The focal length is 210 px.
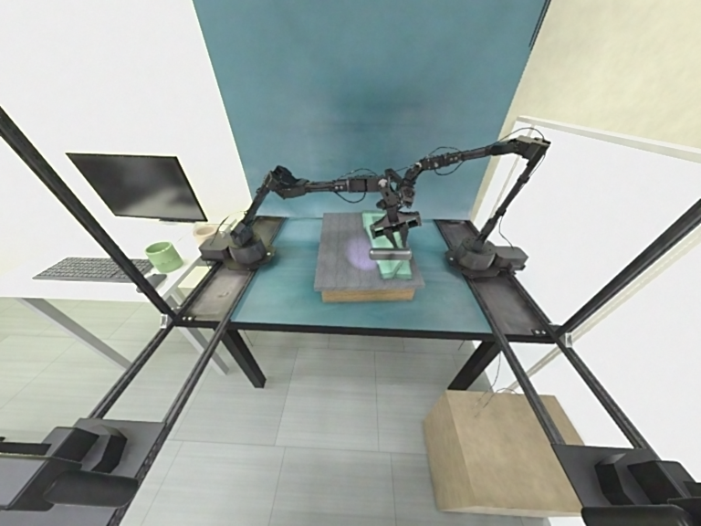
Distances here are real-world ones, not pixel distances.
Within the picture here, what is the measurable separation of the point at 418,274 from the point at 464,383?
72.4 centimetres

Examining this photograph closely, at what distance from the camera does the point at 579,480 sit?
40.2 cm

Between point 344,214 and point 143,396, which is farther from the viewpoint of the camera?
point 143,396

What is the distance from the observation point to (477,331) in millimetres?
676

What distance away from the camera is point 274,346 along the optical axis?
1414 millimetres

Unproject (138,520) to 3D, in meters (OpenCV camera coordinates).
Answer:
(-0.843, 1.020, 0.850)

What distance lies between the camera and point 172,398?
46.38 inches

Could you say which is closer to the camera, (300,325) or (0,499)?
(0,499)

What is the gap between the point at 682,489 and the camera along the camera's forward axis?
323 mm

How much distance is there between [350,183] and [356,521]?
127.7 centimetres

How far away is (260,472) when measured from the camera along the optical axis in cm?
95.5

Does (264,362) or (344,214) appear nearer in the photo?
(344,214)

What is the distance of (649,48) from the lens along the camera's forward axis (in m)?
0.906

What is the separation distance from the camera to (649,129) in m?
1.084

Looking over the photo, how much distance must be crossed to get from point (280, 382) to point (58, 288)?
102.0 cm

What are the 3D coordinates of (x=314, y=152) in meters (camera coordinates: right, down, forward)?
(-0.175, -0.534, 1.039)

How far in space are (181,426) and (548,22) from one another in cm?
246.3
